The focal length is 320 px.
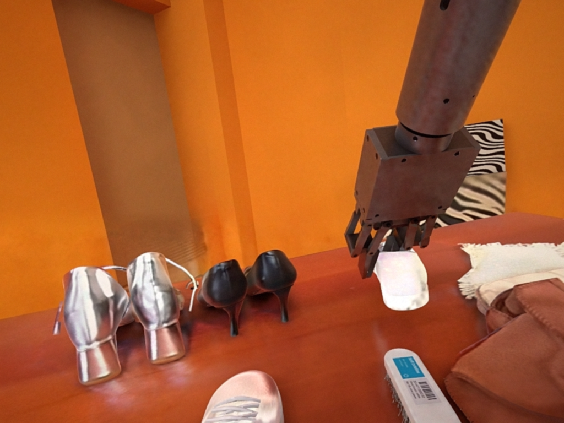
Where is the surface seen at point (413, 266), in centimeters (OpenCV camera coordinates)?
(15.0, 6.3, 36.9)

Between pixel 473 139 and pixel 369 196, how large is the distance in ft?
0.304

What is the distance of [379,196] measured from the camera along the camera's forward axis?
0.921 ft

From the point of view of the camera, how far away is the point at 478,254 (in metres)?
0.589

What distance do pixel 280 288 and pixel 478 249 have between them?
15.99 inches

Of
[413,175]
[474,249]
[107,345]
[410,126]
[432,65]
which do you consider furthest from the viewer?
[474,249]

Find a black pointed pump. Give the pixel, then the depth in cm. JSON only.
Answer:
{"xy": [277, 275], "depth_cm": 45.4}

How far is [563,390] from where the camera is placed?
0.274 metres

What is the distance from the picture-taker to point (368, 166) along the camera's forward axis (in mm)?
279

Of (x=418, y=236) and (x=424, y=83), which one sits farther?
(x=418, y=236)

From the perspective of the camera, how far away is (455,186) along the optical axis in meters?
0.284

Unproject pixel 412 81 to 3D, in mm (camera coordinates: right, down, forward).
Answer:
(88, -87, 217)

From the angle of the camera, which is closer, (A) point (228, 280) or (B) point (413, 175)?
(B) point (413, 175)

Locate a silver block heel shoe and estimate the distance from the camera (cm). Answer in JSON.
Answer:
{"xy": [155, 301], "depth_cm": 40.0}

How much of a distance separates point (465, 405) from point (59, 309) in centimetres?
47.0

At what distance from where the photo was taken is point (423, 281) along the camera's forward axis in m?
0.372

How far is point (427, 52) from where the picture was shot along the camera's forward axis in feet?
0.650

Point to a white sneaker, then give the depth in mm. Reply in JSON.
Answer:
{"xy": [410, 276], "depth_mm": 367}

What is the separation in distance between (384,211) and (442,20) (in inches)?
6.23

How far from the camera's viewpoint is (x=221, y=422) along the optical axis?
24.7 centimetres
